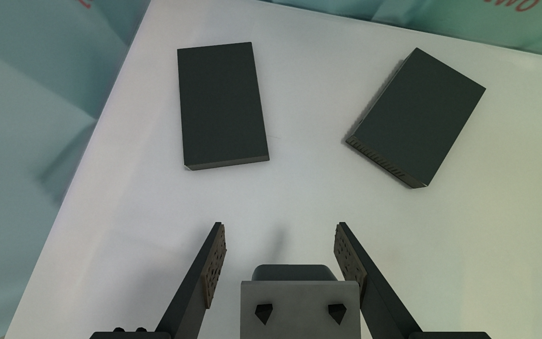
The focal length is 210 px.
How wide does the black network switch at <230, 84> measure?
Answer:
9.7 centimeters
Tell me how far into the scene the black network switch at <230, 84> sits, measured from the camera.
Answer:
25.9 centimeters
